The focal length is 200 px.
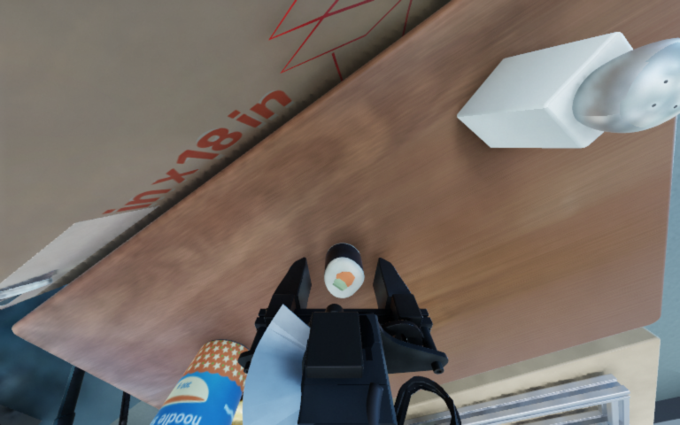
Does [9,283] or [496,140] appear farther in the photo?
[9,283]

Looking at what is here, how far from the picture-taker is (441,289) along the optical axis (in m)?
0.185

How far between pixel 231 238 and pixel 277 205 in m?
0.051

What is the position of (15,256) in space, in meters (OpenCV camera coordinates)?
(-0.204, 0.028, 0.125)

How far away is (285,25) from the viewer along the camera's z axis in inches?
3.02

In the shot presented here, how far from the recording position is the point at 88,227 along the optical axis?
14.2cm

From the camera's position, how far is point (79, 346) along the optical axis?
22.5cm

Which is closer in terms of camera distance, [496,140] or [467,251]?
[496,140]

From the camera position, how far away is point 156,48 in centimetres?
6.0

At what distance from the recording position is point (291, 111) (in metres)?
0.144

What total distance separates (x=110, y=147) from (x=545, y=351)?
1.319 ft

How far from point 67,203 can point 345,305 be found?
7.83 inches

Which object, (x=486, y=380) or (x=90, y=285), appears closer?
(x=90, y=285)

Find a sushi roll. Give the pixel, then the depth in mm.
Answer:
(344, 263), 140 mm

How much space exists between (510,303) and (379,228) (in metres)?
0.156

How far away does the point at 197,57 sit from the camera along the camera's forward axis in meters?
0.070

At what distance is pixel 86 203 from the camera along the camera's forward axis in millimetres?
113

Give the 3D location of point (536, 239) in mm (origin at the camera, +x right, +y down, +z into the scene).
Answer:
(161, 22, 163)
